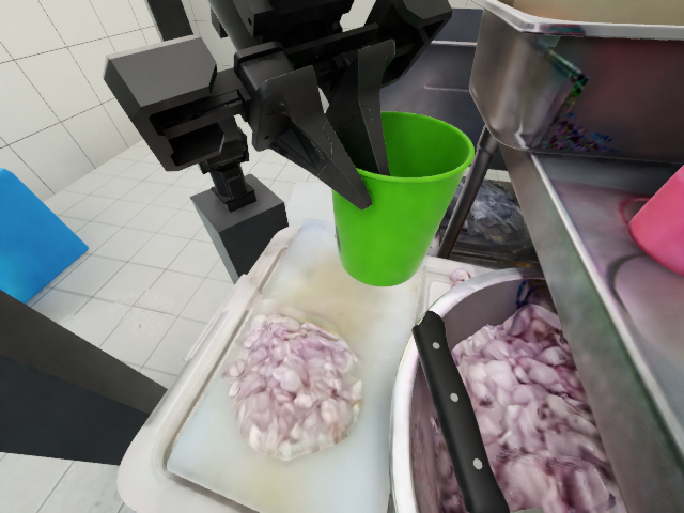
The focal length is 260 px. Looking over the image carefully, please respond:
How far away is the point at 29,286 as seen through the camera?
3.586ft

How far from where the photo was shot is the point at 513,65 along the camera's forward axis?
0.23 m

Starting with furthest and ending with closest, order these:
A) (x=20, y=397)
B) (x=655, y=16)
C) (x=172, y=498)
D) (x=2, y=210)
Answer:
(x=2, y=210)
(x=20, y=397)
(x=655, y=16)
(x=172, y=498)

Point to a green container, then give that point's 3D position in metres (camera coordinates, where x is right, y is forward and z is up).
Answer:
[403, 204], at (0.037, 0.160, 0.031)

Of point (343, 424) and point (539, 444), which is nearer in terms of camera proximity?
point (539, 444)

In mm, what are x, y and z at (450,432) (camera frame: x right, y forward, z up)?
(66, 160, -106)

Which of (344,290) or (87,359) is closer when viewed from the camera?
(344,290)

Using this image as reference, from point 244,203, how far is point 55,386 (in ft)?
1.43

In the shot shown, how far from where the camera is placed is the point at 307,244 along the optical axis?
1.437 feet

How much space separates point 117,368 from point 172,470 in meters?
0.55

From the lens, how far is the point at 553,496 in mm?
166

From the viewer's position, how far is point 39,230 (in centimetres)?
109.3

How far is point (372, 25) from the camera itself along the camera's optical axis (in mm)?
151

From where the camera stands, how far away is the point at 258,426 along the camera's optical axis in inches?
10.24

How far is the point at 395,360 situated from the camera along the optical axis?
0.31 meters

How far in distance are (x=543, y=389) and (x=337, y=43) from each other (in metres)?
0.29

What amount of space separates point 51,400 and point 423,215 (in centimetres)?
67.4

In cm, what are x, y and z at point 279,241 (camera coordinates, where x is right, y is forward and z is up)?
(-10.9, 46.0, 2.7)
